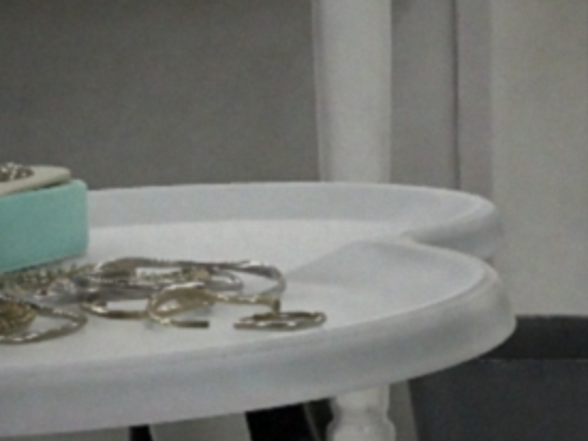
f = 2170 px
Query: Please determine how far apart the spot at pixel (95, 37) and the spot at pixel (582, 431) are. Use m. Just the number.
Result: 0.71
Query: From this vantage point, how far off is the spot at pixel (582, 431)? Use m. Just the number.
Result: 1.70
Query: Need depth of the spot at pixel (187, 101) from the camera. Use m. Just the number.
Result: 2.11
Query: How far back from the lens is the spot at pixel (105, 148)? Use m. Just the number.
Result: 2.16
